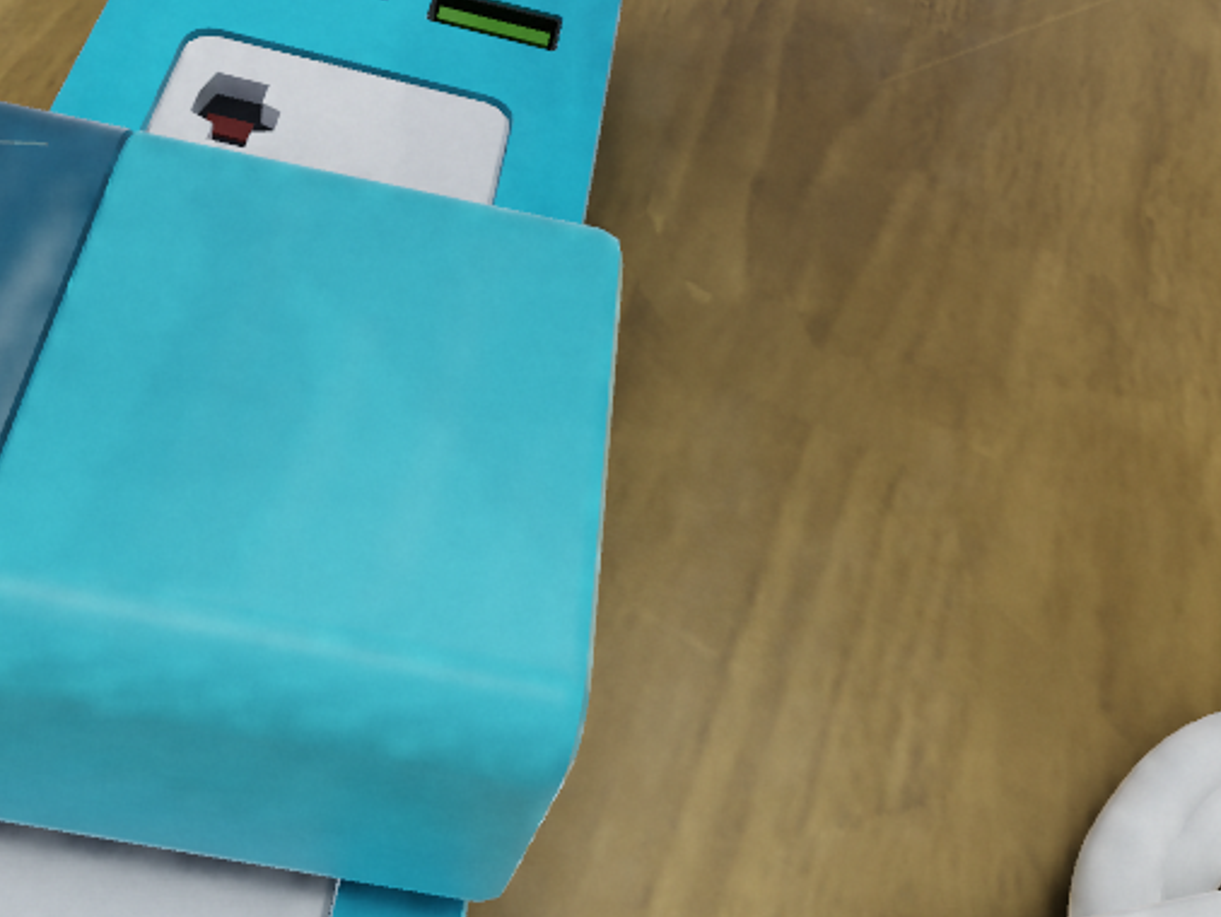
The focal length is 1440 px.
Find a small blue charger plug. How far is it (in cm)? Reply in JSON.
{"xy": [208, 590], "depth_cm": 7.0}
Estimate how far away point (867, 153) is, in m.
0.19
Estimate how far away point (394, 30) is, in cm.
14.2
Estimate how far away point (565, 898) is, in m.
0.12
